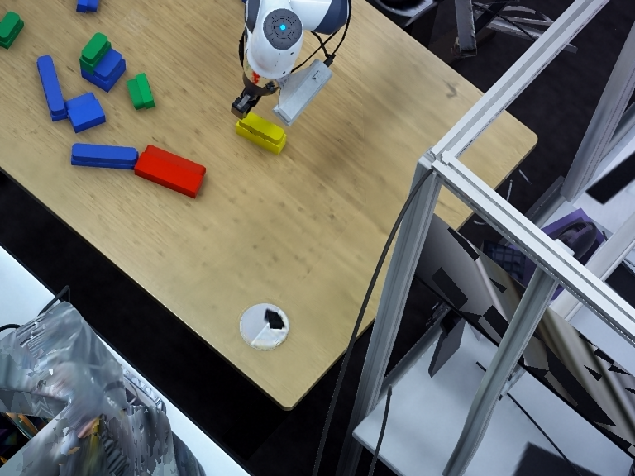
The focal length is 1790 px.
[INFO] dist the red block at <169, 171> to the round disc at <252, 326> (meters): 0.35
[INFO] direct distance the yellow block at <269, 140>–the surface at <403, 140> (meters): 0.27
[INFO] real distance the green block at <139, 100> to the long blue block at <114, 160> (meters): 0.14
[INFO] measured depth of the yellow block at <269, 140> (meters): 3.45
